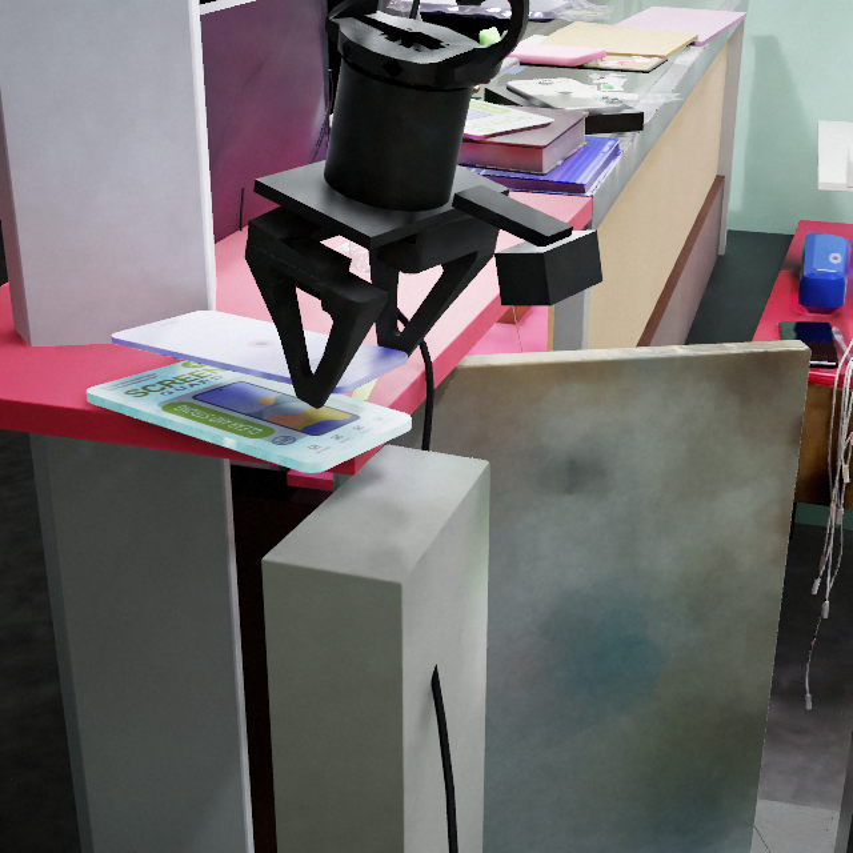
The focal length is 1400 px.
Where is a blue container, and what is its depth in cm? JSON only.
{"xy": [825, 288], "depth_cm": 213.7}
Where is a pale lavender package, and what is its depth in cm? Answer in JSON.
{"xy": [223, 337], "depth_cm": 71.1}
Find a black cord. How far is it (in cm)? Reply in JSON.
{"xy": [451, 832], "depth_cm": 61.9}
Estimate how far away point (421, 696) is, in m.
0.650
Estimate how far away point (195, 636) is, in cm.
87.9
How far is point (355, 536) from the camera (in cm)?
63.6
